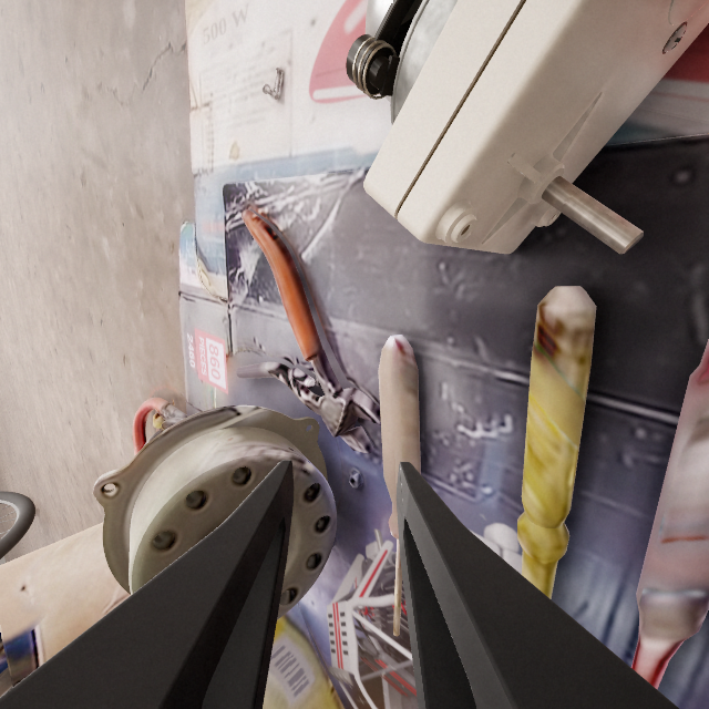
- Determine which is closer to the fingertips between point 425,276 and the screwdriver at 401,431.
- The screwdriver at 401,431
- How far must the end effector move forward until its tips are level with point 330,684, in centimeters?
- 2.7 cm
- Point 330,684 is the target. How far do I shift sideways and vertically to align, in centimeters?
- 1.1 cm left and 19.2 cm down
